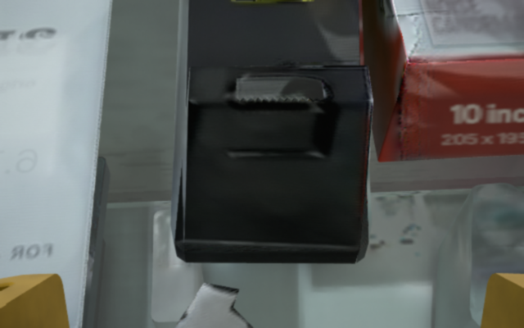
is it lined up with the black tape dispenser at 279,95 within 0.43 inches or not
no
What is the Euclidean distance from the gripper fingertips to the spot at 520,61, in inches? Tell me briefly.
The fingertips are 4 inches from the spot at 520,61.
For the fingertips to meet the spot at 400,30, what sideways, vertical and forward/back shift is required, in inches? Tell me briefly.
Move the gripper 1 inch right, 1 inch up and 3 inches forward.
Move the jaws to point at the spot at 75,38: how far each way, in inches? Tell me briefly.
Move 3 inches left and 0 inches up.
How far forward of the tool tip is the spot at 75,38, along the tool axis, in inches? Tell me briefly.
6 inches forward.
